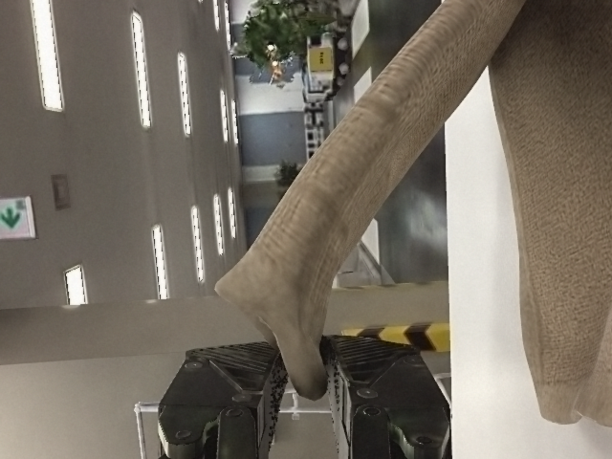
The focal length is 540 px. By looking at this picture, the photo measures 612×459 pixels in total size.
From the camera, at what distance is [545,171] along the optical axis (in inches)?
10.75

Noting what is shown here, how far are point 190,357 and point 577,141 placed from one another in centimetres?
19.4

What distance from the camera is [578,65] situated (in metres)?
0.237

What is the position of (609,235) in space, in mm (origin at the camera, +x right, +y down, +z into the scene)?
(127, 3, 225)

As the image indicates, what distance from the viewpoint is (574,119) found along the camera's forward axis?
245 mm

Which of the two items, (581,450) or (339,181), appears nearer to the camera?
(339,181)

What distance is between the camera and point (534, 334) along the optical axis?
28.6 centimetres

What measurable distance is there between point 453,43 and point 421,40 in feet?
0.037

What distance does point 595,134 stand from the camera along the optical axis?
229 millimetres

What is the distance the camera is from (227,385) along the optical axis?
0.142 metres

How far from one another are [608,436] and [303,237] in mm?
195

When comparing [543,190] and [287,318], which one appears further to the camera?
[543,190]

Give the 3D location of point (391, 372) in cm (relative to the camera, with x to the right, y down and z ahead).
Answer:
(2.3, 3.9, 14.8)

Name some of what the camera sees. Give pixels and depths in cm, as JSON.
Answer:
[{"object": "rack", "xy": [140, 407], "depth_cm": 190.6}]

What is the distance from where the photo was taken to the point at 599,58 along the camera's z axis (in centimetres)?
22.3

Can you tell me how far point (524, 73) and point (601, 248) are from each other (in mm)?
107

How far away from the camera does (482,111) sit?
1.272 ft
